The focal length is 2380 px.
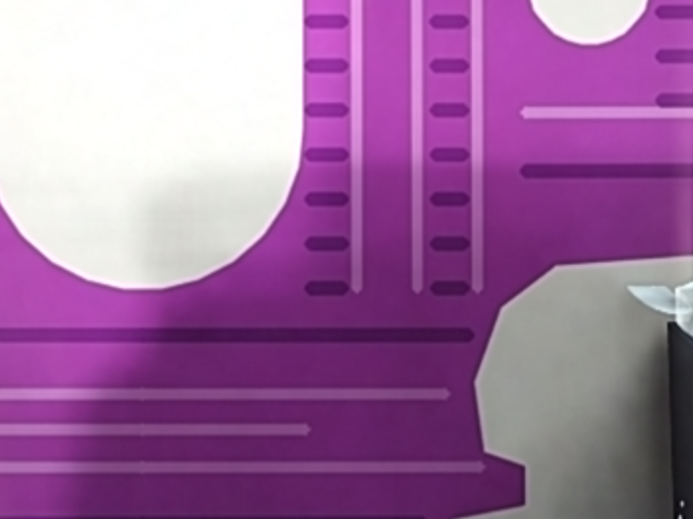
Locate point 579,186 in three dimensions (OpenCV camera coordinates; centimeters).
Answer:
(1.0, -0.3, 10.3)

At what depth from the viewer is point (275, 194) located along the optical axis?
0.102 metres

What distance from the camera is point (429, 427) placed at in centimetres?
10.3

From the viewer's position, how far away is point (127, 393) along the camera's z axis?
0.102 meters

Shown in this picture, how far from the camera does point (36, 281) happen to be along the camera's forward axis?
0.334 ft

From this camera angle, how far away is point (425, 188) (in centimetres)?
10.3

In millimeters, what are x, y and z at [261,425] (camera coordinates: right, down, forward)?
(-4, 7, 102)

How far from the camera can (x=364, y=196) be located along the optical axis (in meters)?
0.102

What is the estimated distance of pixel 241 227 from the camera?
102mm

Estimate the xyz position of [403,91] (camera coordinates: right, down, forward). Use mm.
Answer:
(2, -7, 103)

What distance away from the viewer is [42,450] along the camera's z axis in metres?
0.102

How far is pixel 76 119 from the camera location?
102 millimetres
